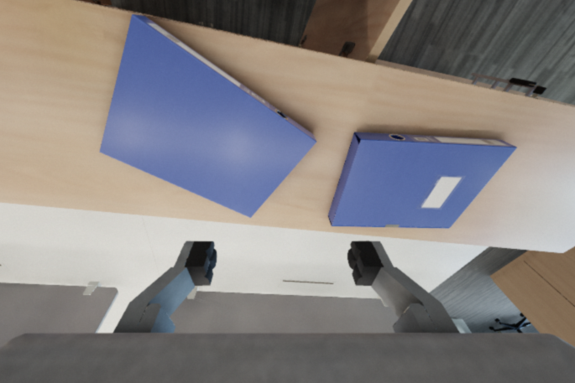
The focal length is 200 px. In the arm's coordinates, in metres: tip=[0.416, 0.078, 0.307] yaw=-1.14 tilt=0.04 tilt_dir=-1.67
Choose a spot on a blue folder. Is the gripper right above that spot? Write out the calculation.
Blue folder: pixel (364, 199)
Spot straight below the gripper: (271, 100)
Gap right in the image ≈ 0.209 m
Gap up in the image ≈ -0.205 m
Image right, in the arm's axes = (cos(yaw), sin(yaw)) = (cos(-1.14), sin(-1.14)) = (0.418, -0.909)
Image up, in the arm's axes = (-sin(yaw), cos(yaw)) = (0.909, 0.418)
Move = gap right × image right + gap up × image up = 0.209 × (0.418, -0.909) + (-0.205) × (0.909, 0.418) = (-0.099, -0.276) m
Goal = tip + move = (0.416, 0.078) + (-0.099, -0.276) = (0.317, -0.198) m
Distance to move = √((-0.099)² + (-0.276)²) = 0.293 m
Lined up (within 0.02 m)? 0.293 ≥ 0.02, so no
